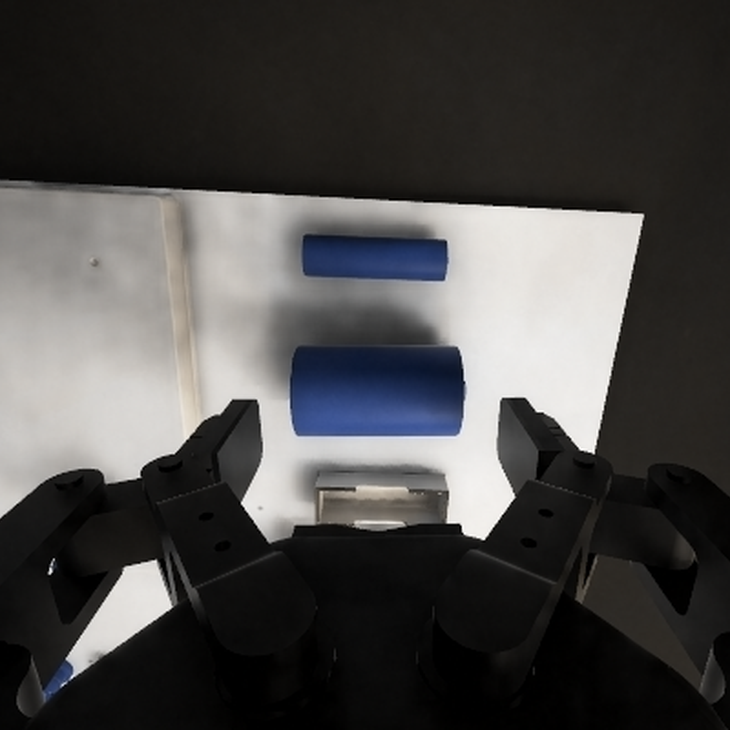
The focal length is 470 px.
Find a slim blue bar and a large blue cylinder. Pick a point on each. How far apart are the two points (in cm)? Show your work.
Slim blue bar: pixel (365, 252), depth ≈ 15.9 cm
Large blue cylinder: pixel (376, 396), depth ≈ 15.6 cm
Offset in the image plane ≈ 4.8 cm
Depth offset = 15.9 - 15.6 = 0.3 cm
Total distance = √(offset in the image plane² + depth offset²) = √(4.8² + 0.3²) = 4.8 cm
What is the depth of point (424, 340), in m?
0.184
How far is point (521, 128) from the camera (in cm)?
16.7
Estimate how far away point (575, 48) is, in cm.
16.0
